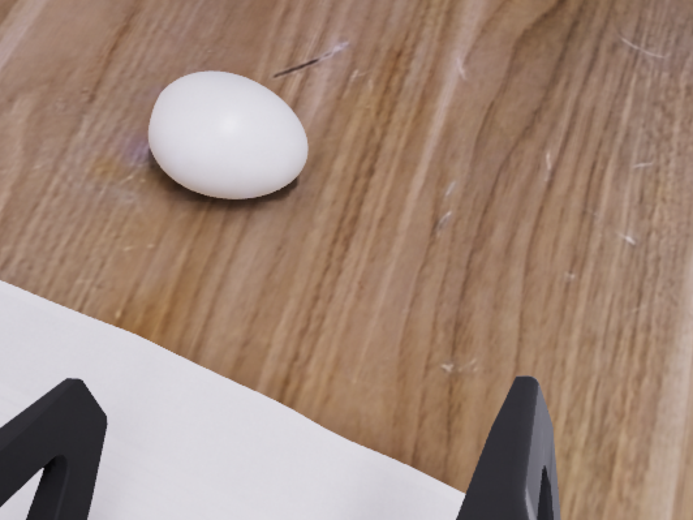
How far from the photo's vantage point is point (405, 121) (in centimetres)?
52.4

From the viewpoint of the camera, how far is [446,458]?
0.424 m

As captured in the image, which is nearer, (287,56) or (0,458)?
(0,458)

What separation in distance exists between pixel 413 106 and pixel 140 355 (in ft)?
0.530

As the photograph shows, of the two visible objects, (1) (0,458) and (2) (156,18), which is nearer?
(1) (0,458)

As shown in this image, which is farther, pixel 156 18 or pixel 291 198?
pixel 156 18

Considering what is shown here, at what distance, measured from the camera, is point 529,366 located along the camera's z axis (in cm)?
45.0

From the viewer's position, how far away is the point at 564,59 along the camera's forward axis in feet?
1.819

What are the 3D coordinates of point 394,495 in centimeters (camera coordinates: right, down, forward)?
(1.4, 7.1, 40.5)

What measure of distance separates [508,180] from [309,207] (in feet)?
0.254

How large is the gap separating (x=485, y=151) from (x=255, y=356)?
13.2cm

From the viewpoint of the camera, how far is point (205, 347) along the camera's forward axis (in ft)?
1.465

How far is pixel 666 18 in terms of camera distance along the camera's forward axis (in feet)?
1.890

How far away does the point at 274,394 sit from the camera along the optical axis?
1.430 ft

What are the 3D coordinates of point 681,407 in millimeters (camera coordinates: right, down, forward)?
(111, 49, 443)

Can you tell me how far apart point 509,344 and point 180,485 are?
0.123 meters

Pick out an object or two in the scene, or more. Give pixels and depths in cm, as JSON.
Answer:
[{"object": "white egg", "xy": [255, 153], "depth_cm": 46.2}]

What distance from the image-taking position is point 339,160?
0.508 meters
